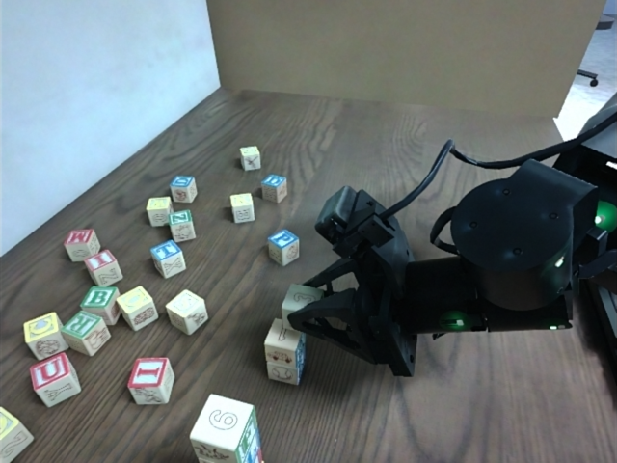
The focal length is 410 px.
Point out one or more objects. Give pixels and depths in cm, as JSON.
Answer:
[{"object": "block", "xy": [138, 301], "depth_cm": 44.8}]

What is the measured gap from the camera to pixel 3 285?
0.508 metres

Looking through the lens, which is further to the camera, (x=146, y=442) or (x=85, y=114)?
(x=85, y=114)

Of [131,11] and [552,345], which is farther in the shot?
[131,11]

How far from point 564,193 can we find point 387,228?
94mm

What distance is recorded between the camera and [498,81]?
0.899 meters

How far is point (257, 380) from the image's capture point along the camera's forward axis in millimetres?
407

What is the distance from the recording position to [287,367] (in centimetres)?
38.6

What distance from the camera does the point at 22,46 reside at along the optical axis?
53.2cm

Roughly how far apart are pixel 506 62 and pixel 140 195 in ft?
2.575

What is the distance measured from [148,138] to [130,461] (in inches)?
24.74

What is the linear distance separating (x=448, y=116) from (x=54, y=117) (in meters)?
0.768

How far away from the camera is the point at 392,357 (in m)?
0.290

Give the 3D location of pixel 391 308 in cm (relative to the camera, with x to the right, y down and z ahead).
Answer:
(5.8, 5.3, 28.2)

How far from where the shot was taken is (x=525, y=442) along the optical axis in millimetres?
361

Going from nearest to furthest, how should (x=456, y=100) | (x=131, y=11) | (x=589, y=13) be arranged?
(x=131, y=11) → (x=589, y=13) → (x=456, y=100)

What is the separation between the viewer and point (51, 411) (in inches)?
15.04

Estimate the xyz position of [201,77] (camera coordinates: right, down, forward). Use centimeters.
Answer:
(-25.6, -36.6, 97.4)
